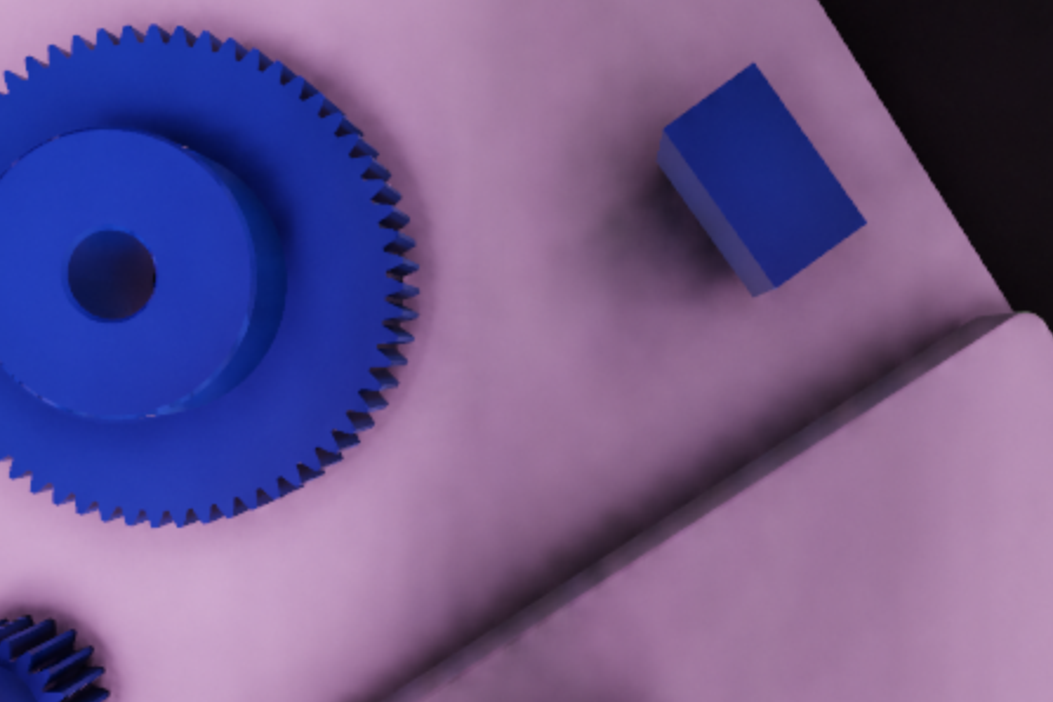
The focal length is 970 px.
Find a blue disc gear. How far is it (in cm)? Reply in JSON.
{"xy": [243, 213], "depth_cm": 11.0}
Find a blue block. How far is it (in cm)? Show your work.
Position in the image: (738, 199)
Edge pixels: (699, 103), (812, 262)
Apparent size = √((812 − 699)² + (262 − 103)²) = 195 px
True size ≈ 2.1 cm
Depth = focal length × true size ÷ apparent size = 970 × 2.1 ÷ 195 = 10.4 cm
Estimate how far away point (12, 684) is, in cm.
12.2
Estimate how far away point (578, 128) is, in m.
0.129
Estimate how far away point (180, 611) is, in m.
0.133
